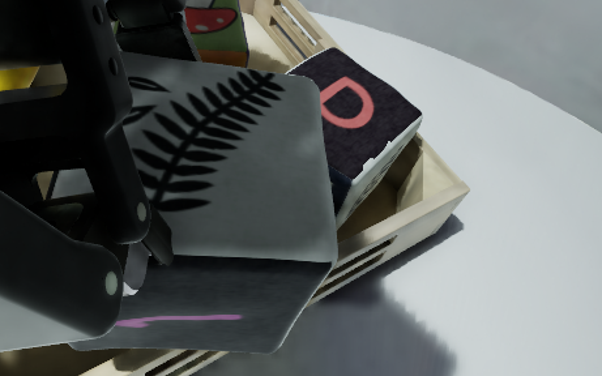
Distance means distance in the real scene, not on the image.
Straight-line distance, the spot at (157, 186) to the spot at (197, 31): 183 millimetres.
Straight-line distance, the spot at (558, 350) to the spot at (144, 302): 281 millimetres.
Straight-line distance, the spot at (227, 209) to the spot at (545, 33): 630 millimetres.
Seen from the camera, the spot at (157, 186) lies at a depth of 127 millimetres.
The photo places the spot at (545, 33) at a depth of 598 millimetres.
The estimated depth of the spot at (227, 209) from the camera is 127 millimetres.
